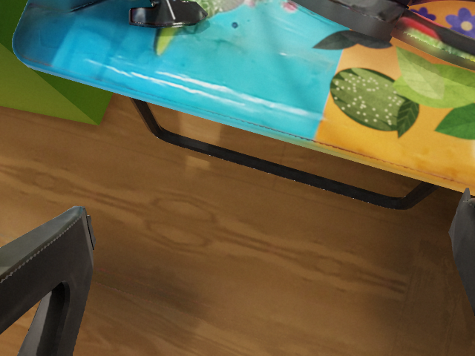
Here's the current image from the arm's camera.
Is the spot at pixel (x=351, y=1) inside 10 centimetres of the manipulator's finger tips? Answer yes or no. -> no
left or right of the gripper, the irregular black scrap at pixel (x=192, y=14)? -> left
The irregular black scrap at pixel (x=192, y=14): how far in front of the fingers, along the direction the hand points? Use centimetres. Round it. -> 23
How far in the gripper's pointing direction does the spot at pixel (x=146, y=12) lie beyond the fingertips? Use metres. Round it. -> 0.23
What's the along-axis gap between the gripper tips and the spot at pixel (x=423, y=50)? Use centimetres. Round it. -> 20
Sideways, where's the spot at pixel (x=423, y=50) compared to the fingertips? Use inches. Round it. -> right 4
